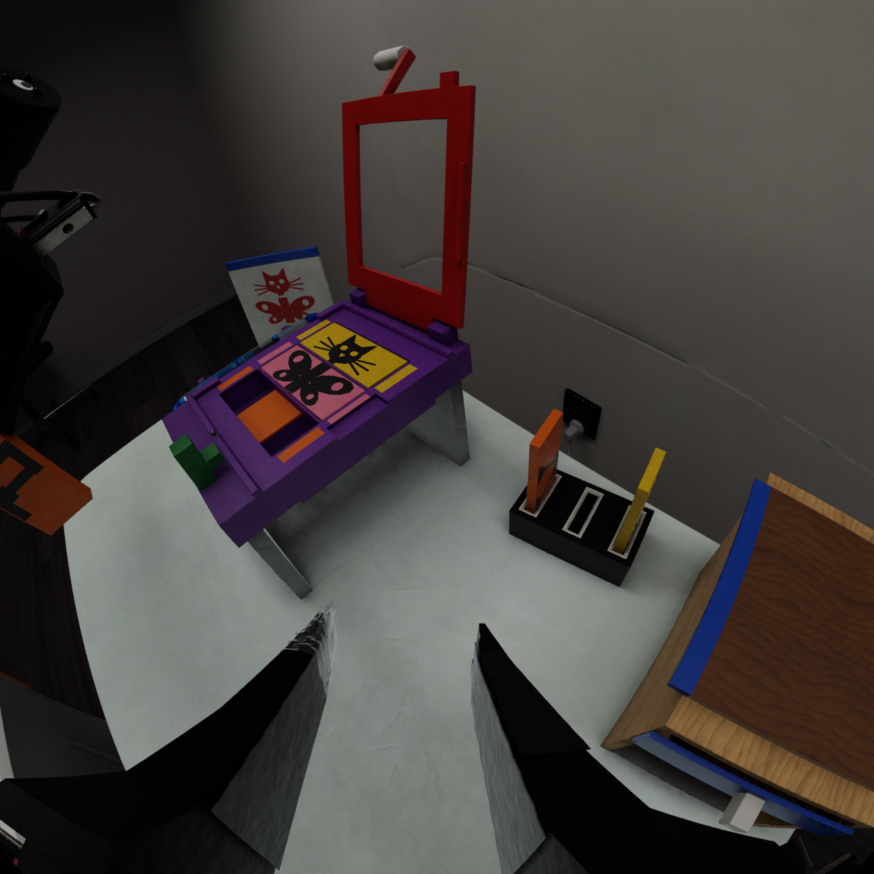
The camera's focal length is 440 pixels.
the black tile rack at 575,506 lateral offset from the fingertips: right 104 millimetres
fingertip advance needed to reach the craft station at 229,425: 173 millimetres
required vertical end effector shift to the orange rectangular tile at 23,478, wrist frame: up 22 millimetres
L/R of the spot at 795,650 w.r.t. gripper: right
the craft station L/R of the fingertips: left
required end effector move to reach the spot at 11,448: left 157 millimetres, up 38 millimetres, forward 27 millimetres
finger-to-spot at 845,557 gap: 209 millimetres
the black tile rack approach depth from the fingertips: 179 millimetres
